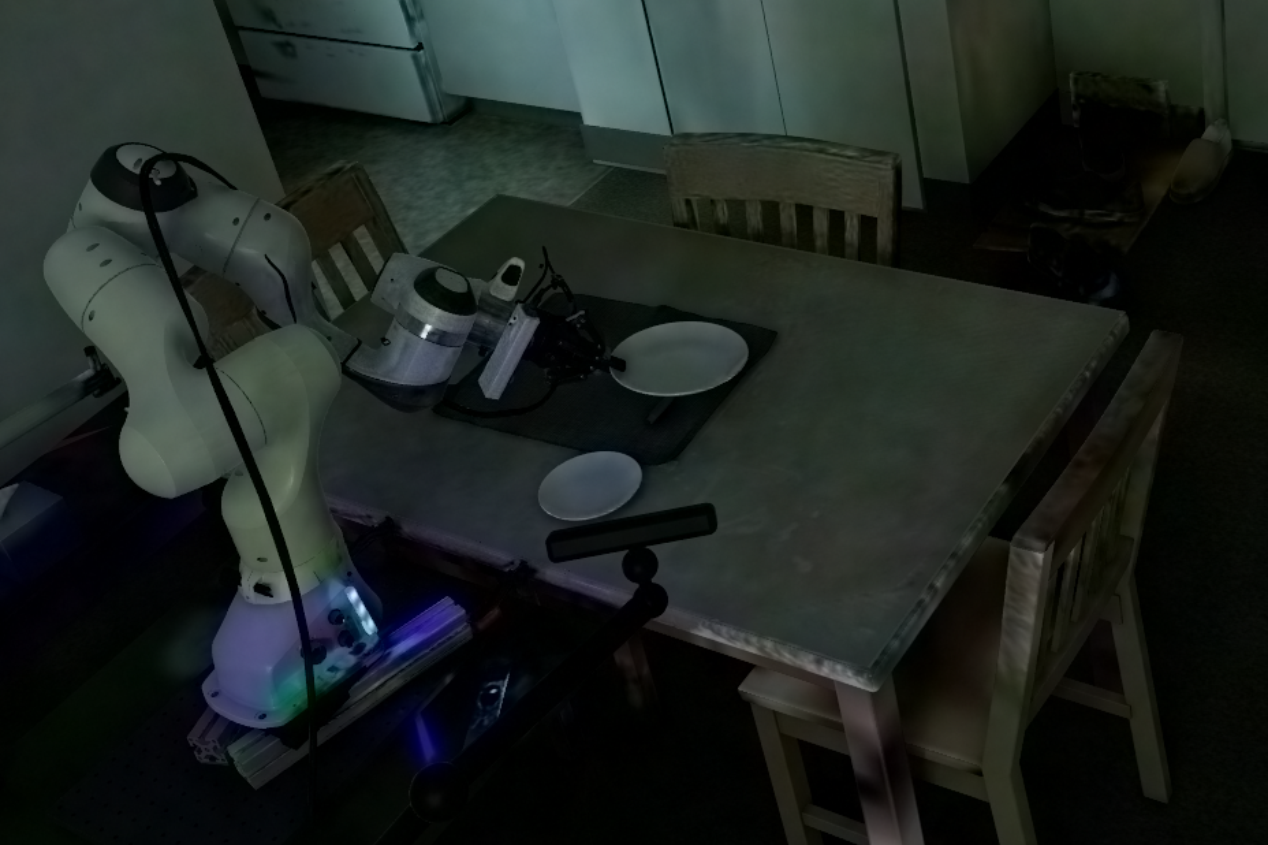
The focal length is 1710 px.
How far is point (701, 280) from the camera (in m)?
2.710
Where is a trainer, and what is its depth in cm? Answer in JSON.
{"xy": [1074, 261], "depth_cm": 384.0}
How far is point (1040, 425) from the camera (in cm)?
227.7
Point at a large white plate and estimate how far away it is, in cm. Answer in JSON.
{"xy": [704, 352], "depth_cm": 245.2}
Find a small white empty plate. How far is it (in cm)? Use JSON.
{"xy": [601, 488], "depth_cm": 229.1}
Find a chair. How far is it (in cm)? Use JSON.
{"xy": [1004, 678], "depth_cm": 208.0}
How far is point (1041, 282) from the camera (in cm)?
393.6
